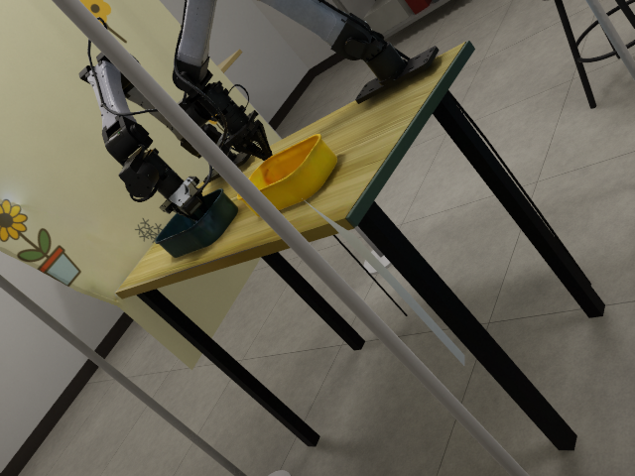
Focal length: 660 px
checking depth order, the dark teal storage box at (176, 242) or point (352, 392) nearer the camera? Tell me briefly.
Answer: That would be the dark teal storage box at (176, 242).
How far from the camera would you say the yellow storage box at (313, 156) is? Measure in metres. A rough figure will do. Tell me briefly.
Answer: About 1.2 meters.
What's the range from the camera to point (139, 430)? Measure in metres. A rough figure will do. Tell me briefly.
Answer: 2.9 meters or so.
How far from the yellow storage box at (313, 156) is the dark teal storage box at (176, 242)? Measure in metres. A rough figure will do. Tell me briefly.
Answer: Somewhere around 0.4 meters.
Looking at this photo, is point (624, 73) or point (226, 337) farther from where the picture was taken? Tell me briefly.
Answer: Point (226, 337) is more distant.
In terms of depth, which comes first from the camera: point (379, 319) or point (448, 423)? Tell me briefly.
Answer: Point (379, 319) is closer.
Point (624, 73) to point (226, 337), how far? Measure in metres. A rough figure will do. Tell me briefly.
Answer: ~1.9 meters
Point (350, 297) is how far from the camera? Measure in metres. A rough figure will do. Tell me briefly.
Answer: 0.9 meters or so.
